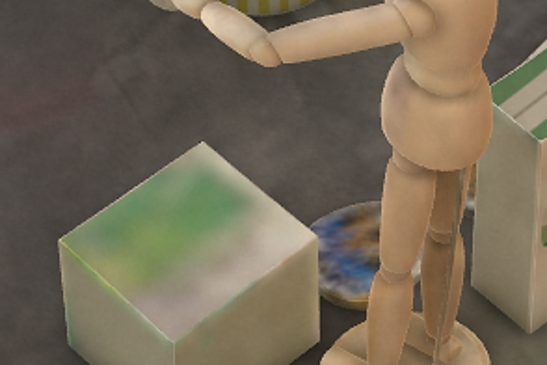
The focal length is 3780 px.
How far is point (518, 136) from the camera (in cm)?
157.2
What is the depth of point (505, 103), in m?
1.574
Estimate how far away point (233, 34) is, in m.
1.431
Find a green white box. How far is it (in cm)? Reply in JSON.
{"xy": [209, 311], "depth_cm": 157.4}
